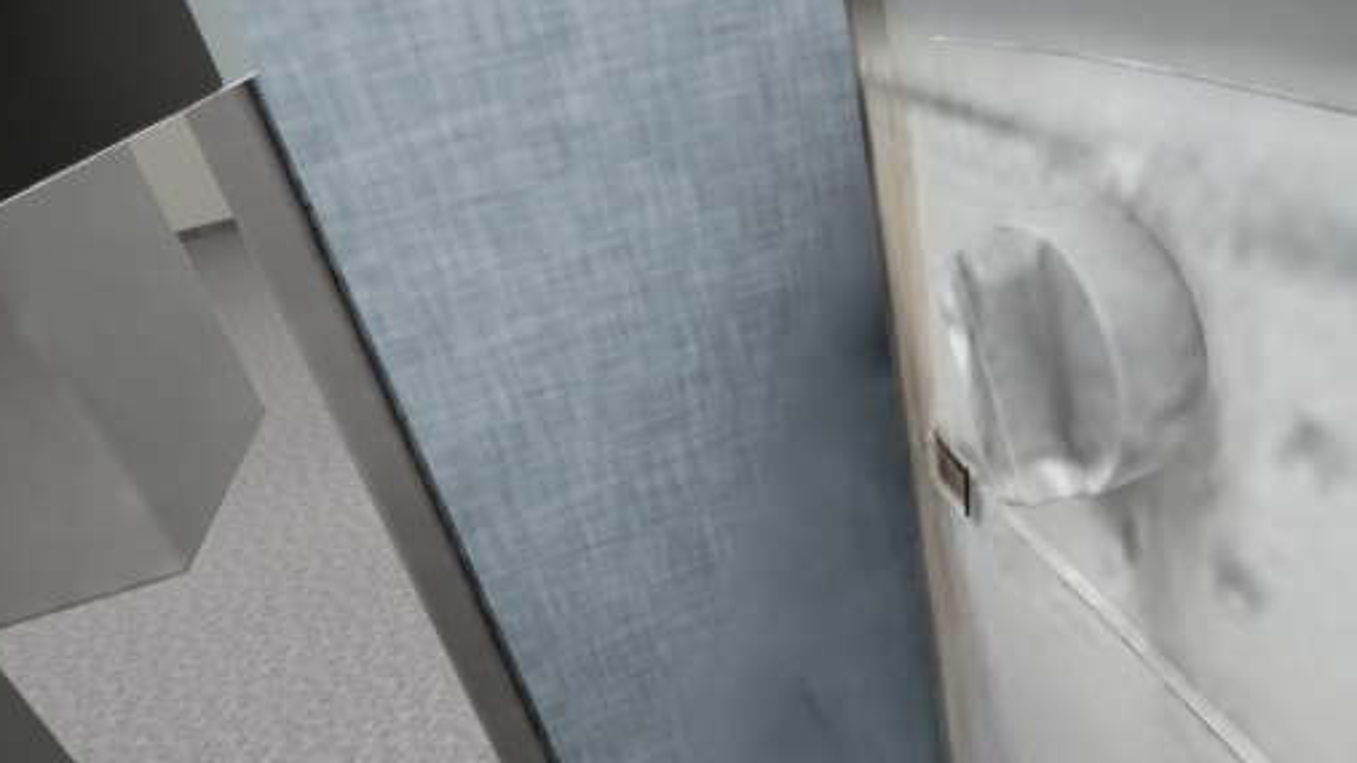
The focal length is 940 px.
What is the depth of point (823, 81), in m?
0.293
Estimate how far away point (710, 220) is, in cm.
30.1
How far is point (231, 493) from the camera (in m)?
1.425
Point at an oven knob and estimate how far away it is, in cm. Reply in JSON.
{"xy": [1034, 330], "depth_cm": 13.2}
